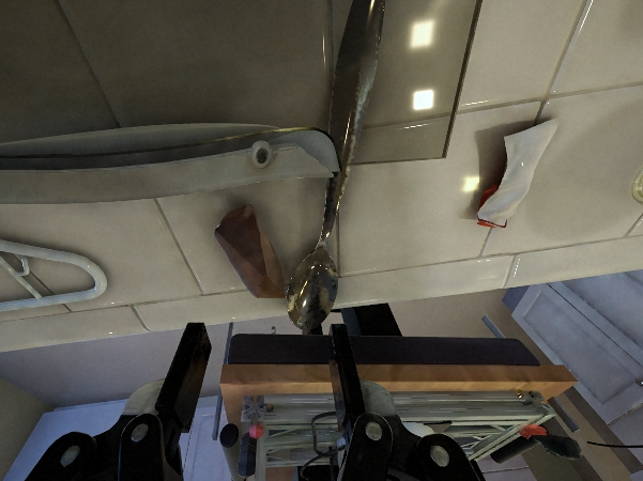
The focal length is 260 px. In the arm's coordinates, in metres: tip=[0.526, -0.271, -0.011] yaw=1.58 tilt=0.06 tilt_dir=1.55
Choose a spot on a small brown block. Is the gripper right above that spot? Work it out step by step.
Small brown block: at (238, 233)
Going straight down, the gripper lands at: (269, 276)
Gap right in the image ≈ -0.017 m
Gap up in the image ≈ 0.025 m
Image right, in the arm's axes = (cos(yaw), sin(yaw)) = (cos(1.58), sin(1.58)) = (-0.009, 1.000)
Image up, in the arm's axes = (-sin(yaw), cos(yaw)) = (-1.000, -0.009)
Move = gap right × image right + gap up × image up = -0.017 × (-0.009, 1.000) + 0.025 × (-1.000, -0.009) = (-0.025, -0.017) m
Target = tip + move = (0.526, -0.271) + (-0.025, -0.017) = (0.501, -0.288) m
Length of the move = √((-0.025)² + (-0.017)²) = 0.030 m
Lined up (within 0.02 m)? 0.030 ≥ 0.02, so no
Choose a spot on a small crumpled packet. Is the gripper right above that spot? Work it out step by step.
Small crumpled packet: at (499, 205)
Going straight down, the gripper lands at: (269, 276)
Gap right in the image ≈ 0.148 m
Gap up in the image ≈ 0.028 m
Image right, in the arm's axes = (cos(yaw), sin(yaw)) = (cos(1.58), sin(1.58)) = (-0.009, 1.000)
Image up, in the arm's axes = (-sin(yaw), cos(yaw)) = (-1.000, -0.009)
Move = gap right × image right + gap up × image up = 0.148 × (-0.009, 1.000) + 0.028 × (-1.000, -0.009) = (-0.029, 0.148) m
Target = tip + move = (0.526, -0.271) + (-0.029, 0.148) = (0.497, -0.123) m
Length of the move = √((-0.029)² + 0.148²) = 0.151 m
Lined up (within 0.02 m)? 0.151 ≥ 0.02, so no
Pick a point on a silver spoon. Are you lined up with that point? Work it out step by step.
Silver spoon: at (320, 268)
Going straight down, the gripper lands at: (269, 276)
Gap right in the image ≈ 0.037 m
Gap up in the image ≈ -0.026 m, ignoring height (the point only appears above the landing spot because of the viewpoint)
Image right, in the arm's axes = (cos(yaw), sin(yaw)) = (cos(1.58), sin(1.58)) = (-0.009, 1.000)
Image up, in the arm's axes = (-sin(yaw), cos(yaw)) = (-1.000, -0.009)
Move = gap right × image right + gap up × image up = 0.037 × (-0.009, 1.000) + (-0.026) × (-1.000, -0.009) = (0.026, 0.037) m
Target = tip + move = (0.526, -0.271) + (0.026, 0.037) = (0.552, -0.234) m
Length of the move = √(0.026² + 0.037²) = 0.045 m
Lined up (within 0.02 m)? 0.045 ≥ 0.02, so no
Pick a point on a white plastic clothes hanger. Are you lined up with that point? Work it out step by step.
White plastic clothes hanger: at (28, 250)
Going straight down, the gripper lands at: (269, 276)
Gap right in the image ≈ -0.155 m
Gap up in the image ≈ 0.004 m
Image right, in the arm's axes = (cos(yaw), sin(yaw)) = (cos(1.58), sin(1.58)) = (-0.009, 1.000)
Image up, in the arm's axes = (-sin(yaw), cos(yaw)) = (-1.000, -0.009)
Move = gap right × image right + gap up × image up = -0.155 × (-0.009, 1.000) + 0.004 × (-1.000, -0.009) = (-0.003, -0.155) m
Target = tip + move = (0.526, -0.271) + (-0.003, -0.155) = (0.523, -0.426) m
Length of the move = √((-0.003)² + (-0.155)²) = 0.155 m
Lined up (within 0.02 m)? 0.155 ≥ 0.02, so no
